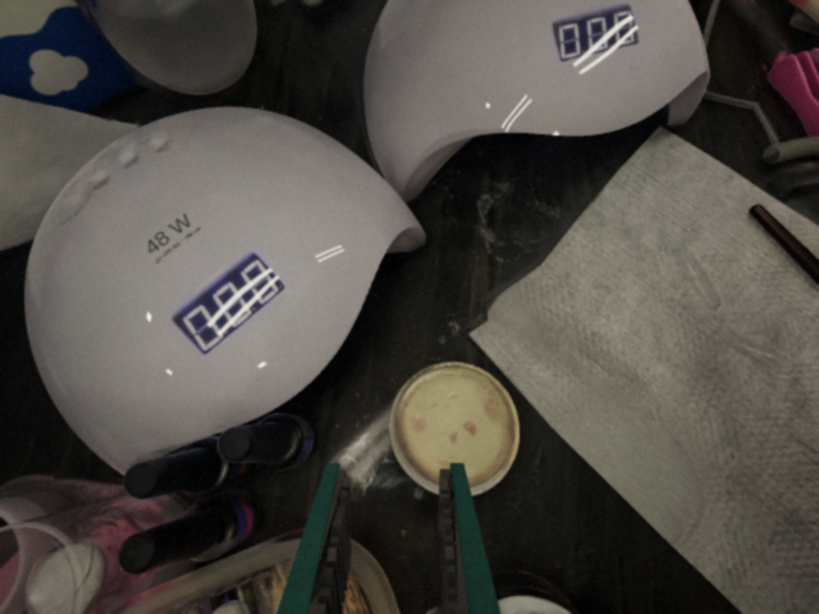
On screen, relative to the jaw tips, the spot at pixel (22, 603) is lower.
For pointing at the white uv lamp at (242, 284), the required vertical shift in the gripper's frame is up.
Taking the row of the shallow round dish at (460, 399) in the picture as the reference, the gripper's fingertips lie below it.
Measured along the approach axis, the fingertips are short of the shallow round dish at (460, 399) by 3 inches.
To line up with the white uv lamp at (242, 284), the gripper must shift left.
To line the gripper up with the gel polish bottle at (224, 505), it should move 3 inches to the left and 2 inches down.
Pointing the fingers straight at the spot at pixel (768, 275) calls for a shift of 8 inches to the right and 1 inch up.
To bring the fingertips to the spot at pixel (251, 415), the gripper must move 2 inches to the left, 0 inches up and 1 inch forward.
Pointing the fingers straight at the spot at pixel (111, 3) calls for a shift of 6 inches to the left and 6 inches up.
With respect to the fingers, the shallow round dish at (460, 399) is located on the right.
